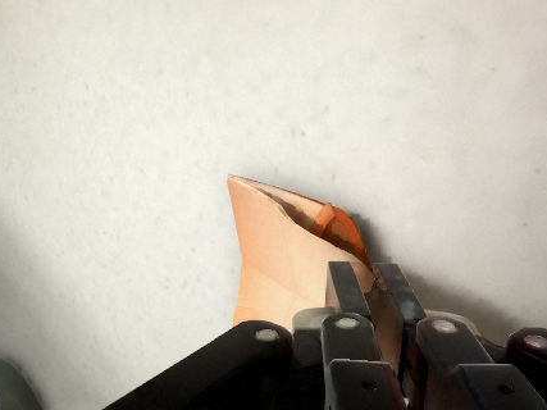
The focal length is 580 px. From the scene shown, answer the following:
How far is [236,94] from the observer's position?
10.05 inches

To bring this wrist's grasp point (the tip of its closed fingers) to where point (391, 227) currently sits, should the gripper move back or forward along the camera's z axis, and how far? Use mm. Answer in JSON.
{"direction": "forward", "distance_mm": 30}

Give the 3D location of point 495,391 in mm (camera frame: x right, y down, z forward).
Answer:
(38, 32, 99)

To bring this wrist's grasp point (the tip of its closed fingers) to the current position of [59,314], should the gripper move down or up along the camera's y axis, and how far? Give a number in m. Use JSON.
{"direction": "down", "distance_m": 0.055}

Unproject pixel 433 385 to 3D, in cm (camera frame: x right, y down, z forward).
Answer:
(3.3, 3.7, 11.8)

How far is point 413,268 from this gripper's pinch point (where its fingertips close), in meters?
0.035

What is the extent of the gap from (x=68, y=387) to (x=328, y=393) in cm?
38.1

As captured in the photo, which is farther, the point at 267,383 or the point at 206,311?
the point at 206,311

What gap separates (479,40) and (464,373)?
0.110 metres

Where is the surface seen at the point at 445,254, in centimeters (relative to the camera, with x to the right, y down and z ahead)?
(5.7, 1.6, 19.1)

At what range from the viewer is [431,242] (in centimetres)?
19.5

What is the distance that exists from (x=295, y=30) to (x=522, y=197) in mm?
108

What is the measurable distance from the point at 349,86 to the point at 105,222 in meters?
0.205

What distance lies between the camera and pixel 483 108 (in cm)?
17.6

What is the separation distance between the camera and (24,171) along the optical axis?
0.441 m

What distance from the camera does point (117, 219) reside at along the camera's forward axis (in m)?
0.346

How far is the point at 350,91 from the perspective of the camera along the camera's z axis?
21.1 cm

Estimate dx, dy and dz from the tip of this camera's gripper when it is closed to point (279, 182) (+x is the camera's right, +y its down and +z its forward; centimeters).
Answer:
(-2.3, -3.7, 6.7)

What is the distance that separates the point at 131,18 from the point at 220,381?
0.251 meters

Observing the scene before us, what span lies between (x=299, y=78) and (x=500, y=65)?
0.264ft

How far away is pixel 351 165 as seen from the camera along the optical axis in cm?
21.4

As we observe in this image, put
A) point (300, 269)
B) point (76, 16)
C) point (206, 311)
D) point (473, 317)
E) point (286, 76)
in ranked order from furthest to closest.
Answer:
point (76, 16) > point (206, 311) > point (286, 76) > point (300, 269) > point (473, 317)

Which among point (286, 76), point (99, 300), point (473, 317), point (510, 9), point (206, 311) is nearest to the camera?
point (510, 9)

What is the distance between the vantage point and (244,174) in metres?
0.258

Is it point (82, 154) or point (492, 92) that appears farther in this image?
point (82, 154)

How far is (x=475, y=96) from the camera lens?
17.7cm

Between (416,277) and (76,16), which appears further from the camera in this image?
(76,16)
